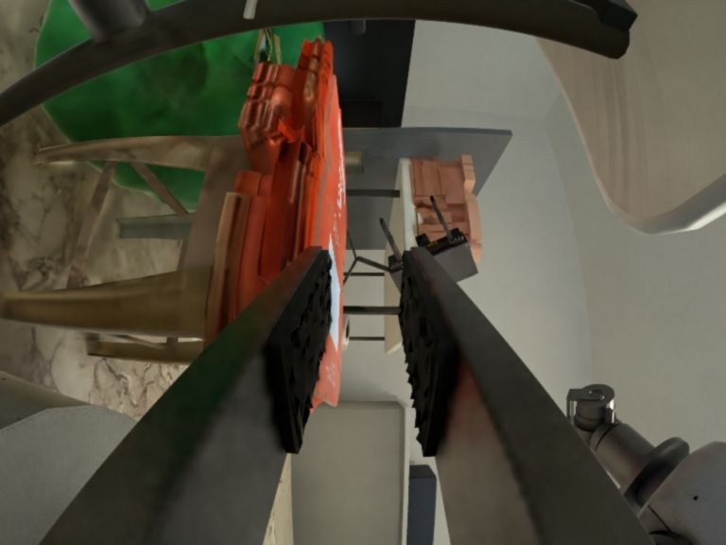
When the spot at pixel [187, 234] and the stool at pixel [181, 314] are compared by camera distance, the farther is the spot at pixel [187, 234].
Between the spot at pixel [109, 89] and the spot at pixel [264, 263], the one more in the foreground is the spot at pixel [264, 263].
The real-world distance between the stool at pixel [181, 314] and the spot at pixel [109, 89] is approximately 36.1 cm.
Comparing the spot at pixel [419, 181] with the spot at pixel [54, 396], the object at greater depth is the spot at pixel [419, 181].
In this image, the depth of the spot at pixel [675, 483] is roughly 23.2 cm.
